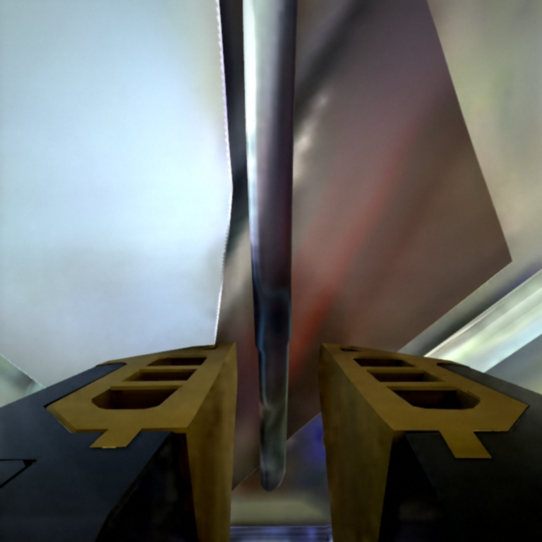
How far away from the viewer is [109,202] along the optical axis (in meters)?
0.073

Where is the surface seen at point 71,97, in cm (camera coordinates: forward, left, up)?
(6.6, 3.9, 3.4)

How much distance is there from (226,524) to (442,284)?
0.080 meters

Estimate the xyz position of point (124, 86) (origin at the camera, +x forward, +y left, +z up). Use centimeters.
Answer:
(6.7, 2.9, 3.6)

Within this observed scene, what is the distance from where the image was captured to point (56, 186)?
0.231ft

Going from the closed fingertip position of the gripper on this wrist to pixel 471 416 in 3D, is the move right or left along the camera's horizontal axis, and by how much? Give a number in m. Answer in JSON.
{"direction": "right", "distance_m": 0.022}

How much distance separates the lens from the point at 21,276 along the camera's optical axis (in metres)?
0.075

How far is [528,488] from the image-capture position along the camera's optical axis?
0.097 ft

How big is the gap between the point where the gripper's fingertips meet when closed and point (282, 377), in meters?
0.007

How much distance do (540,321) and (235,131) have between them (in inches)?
3.83

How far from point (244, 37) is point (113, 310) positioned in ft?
0.215

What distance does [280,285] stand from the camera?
9.0cm

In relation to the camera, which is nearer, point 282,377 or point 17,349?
point 17,349

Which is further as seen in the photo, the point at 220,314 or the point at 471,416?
the point at 220,314

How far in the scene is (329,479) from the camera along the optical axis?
0.078 m

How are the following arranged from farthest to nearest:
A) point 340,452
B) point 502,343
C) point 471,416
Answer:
point 502,343 → point 340,452 → point 471,416

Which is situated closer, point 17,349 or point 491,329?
point 17,349

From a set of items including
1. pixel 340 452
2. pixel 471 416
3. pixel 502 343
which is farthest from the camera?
pixel 502 343

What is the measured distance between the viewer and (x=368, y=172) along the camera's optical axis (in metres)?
0.084

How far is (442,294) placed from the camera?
99 millimetres

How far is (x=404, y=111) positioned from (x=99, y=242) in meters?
0.075

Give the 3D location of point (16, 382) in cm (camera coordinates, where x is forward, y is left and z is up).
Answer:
(8.2, 6.1, -2.7)

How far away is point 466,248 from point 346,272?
0.033m

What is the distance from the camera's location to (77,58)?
64mm

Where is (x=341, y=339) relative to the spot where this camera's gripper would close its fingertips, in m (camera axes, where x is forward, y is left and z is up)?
(0.005, -0.020, 0.007)

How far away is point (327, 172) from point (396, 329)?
5.2 cm
